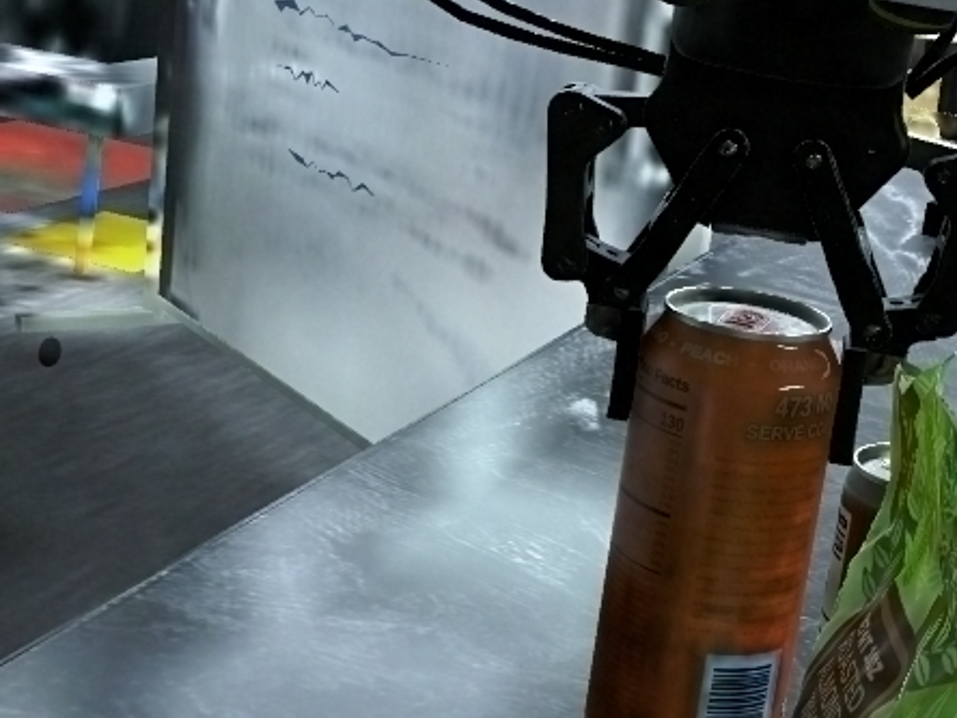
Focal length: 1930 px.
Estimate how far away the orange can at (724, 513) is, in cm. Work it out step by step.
Real size ≈ 6.4 cm
Edges: (616, 495), (814, 528)
Apparent size = √((814 − 616)² + (528 − 495)²) = 201 px
Depth = focal length × real size ÷ apparent size = 1930 × 6.4 ÷ 201 = 61.5 cm
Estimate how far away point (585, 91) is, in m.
0.602
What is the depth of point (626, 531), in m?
0.621
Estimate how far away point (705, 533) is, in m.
0.602
